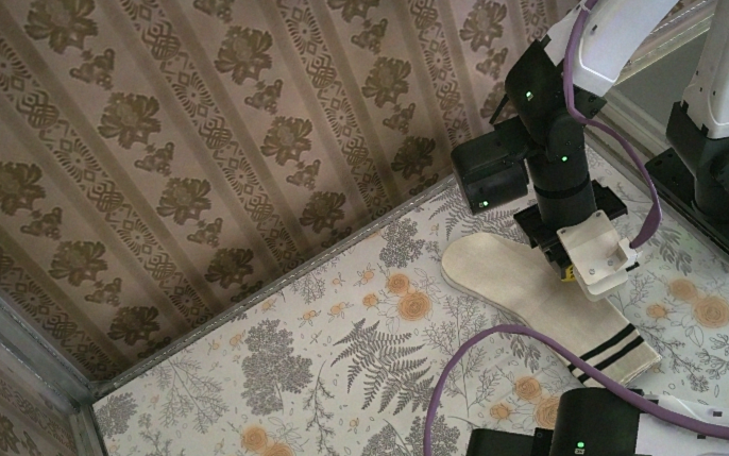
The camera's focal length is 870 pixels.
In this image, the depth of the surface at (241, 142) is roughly 101.3 cm.
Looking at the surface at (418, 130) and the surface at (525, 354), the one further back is the surface at (418, 130).
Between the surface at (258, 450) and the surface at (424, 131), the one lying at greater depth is the surface at (424, 131).
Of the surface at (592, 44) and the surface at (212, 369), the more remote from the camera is the surface at (212, 369).
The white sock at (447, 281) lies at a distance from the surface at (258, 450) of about 29.3 cm.
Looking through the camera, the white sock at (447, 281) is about 103.4 cm away.
